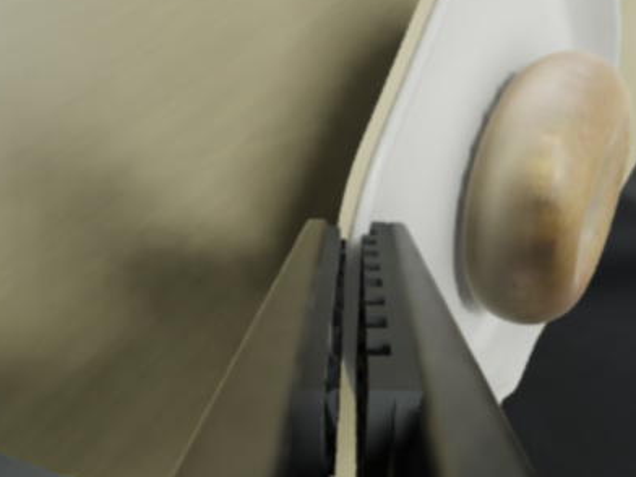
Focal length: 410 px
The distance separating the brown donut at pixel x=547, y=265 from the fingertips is 2.1 inches.
